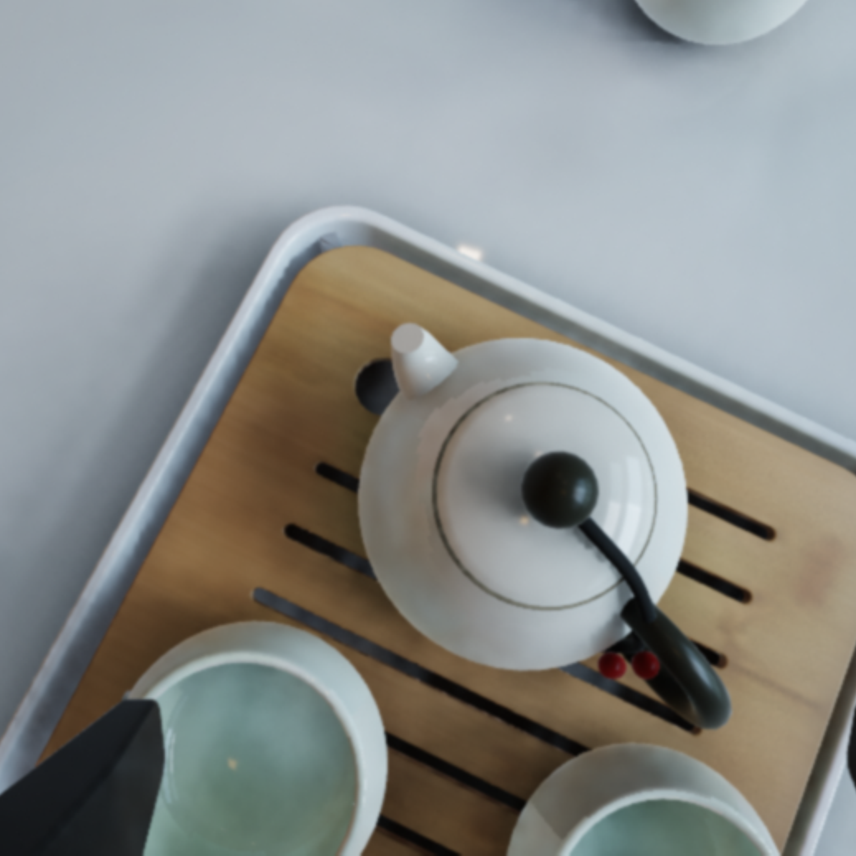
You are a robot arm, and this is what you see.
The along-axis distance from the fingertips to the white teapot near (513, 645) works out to 7 centimetres.
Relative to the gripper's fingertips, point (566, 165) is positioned 4 centimetres to the right, 6 centimetres up and 20 centimetres forward.
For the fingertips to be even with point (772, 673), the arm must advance 11 centimetres.
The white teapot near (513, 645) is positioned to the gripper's right.
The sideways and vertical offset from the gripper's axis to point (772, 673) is 9 centimetres to the right and 7 centimetres down.
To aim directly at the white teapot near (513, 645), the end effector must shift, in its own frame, down.
